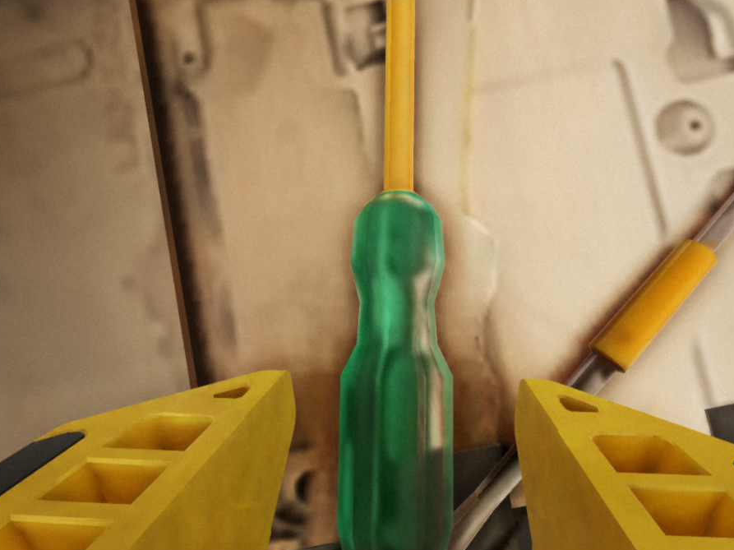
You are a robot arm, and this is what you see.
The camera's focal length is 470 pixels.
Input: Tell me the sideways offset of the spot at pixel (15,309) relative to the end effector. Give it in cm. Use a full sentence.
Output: The lateral offset of the spot at pixel (15,309) from the gripper fingertips is 9.9 cm left.
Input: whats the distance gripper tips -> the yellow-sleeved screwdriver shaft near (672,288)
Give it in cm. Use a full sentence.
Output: The separation between the fingertips and the yellow-sleeved screwdriver shaft near (672,288) measures 7.0 cm.
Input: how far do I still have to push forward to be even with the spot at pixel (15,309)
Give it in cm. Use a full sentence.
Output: The fingertips would draw even with the spot at pixel (15,309) after a forward move of 2.4 cm.
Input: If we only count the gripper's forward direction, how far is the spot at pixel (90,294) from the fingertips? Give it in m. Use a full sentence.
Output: Along the gripper's pointing direction, the spot at pixel (90,294) lies ahead of the fingertips by 0.027 m.
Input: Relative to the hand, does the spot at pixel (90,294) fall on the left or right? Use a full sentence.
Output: In this image, the spot at pixel (90,294) sits on the gripper's left.
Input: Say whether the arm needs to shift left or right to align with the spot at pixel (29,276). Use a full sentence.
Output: Compared with the jaws, the spot at pixel (29,276) is off to the left.
